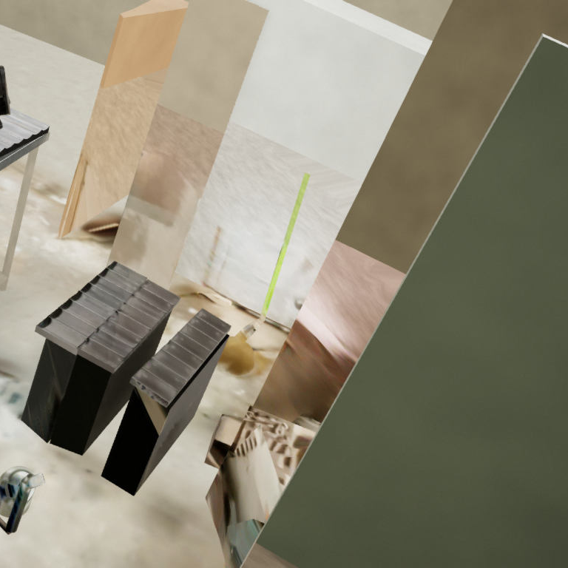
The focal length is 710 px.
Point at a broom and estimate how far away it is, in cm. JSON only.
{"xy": [232, 360], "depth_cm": 296.2}
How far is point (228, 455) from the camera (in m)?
2.102
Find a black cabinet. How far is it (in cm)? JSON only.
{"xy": [135, 334], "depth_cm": 222.6}
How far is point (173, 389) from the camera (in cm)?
209.2
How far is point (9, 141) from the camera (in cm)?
227.9
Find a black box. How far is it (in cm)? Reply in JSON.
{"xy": [143, 422], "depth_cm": 210.5}
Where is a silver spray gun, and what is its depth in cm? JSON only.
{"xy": [7, 499], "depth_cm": 197.1}
